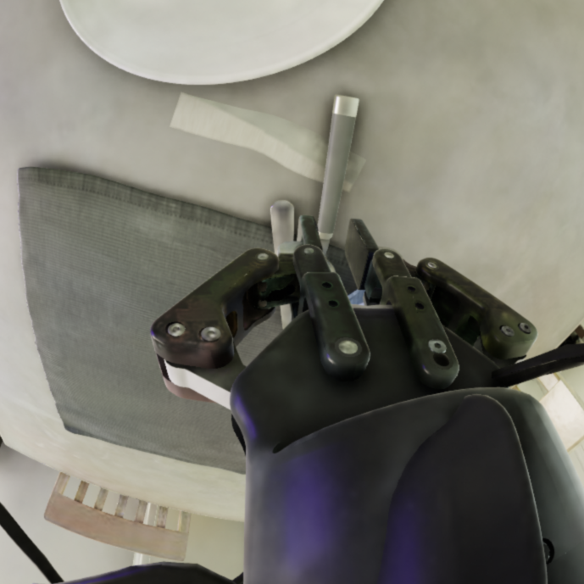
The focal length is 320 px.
(1) Depth-wise, how much farther is the chair @ (x=96, y=523) than the surface at (x=488, y=249)?
Solution: Close to 367 mm.
(2) Please tell me the depth of the surface at (x=76, y=254) as seen from the camera.
Solution: Estimated at 218 mm.
(3) From where this photo was taken, how far away is the surface at (x=429, y=118)?
Solution: Its depth is about 177 mm.
